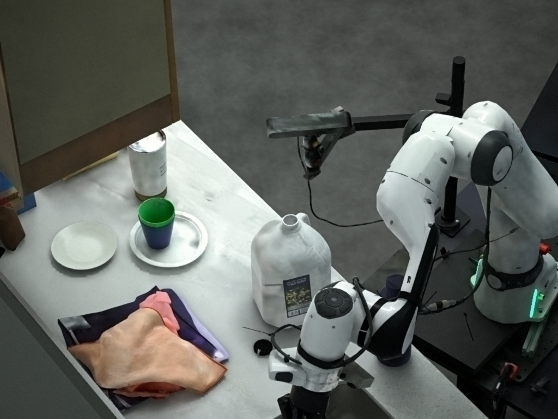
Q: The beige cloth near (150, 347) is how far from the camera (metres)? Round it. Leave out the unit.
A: 3.6
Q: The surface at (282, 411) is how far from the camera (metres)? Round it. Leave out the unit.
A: 3.3
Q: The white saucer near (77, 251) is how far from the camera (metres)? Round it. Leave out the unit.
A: 3.9
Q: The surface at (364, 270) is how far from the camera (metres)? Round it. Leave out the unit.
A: 5.0
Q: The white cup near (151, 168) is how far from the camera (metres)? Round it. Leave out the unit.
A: 3.9
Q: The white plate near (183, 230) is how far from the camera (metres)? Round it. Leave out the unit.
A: 3.9
